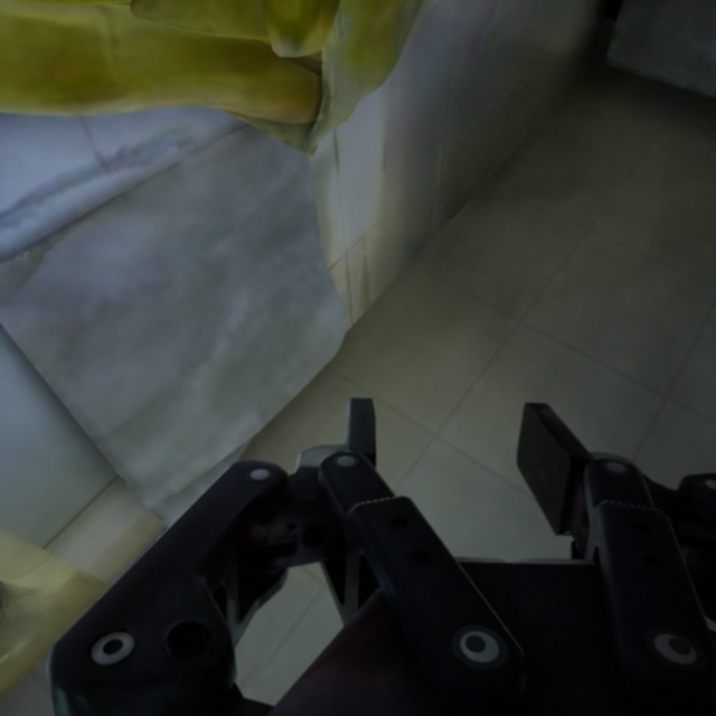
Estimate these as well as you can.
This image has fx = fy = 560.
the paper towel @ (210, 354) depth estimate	25.3cm.
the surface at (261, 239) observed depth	24.7cm.
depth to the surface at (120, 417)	22.8cm.
